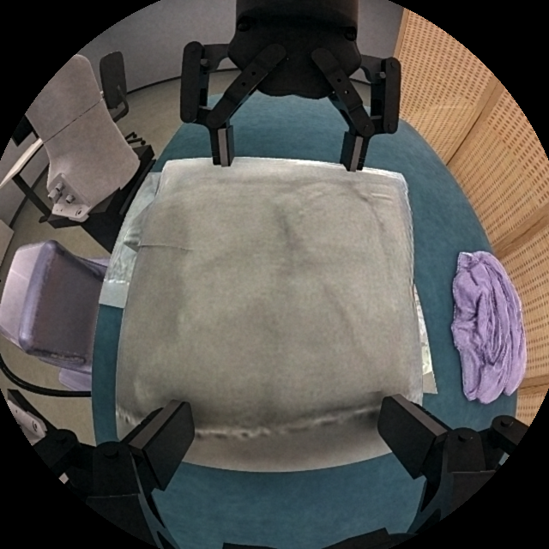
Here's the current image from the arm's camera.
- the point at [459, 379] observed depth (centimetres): 16.5
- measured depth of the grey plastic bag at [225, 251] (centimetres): 9.8
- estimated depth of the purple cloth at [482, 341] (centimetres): 15.4
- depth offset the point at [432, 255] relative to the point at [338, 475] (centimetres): 10.9
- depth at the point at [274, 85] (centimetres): 8.6
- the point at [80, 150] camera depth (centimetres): 14.8
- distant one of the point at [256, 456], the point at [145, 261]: point at [145, 261]
